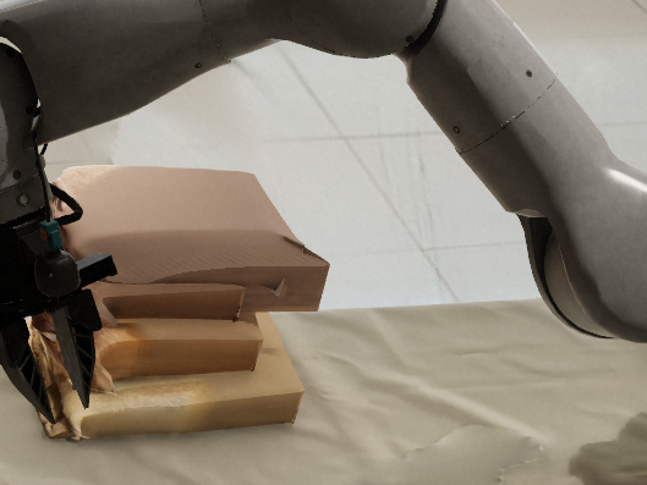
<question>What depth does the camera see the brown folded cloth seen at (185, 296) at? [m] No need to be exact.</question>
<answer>The brown folded cloth seen at (185, 296) sits about 2.7m away.</answer>
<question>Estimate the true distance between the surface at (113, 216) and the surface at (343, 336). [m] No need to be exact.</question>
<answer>Around 0.4m, point to point.</answer>
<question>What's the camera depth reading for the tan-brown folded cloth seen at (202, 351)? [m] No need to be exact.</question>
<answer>Its depth is about 2.7m.</answer>
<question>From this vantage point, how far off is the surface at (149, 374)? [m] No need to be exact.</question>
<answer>Its depth is about 2.7m.</answer>
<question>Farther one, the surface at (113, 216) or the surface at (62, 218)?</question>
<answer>Looks like the surface at (113, 216).</answer>
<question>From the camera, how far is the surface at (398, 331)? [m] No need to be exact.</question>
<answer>Estimated at 2.9m.</answer>
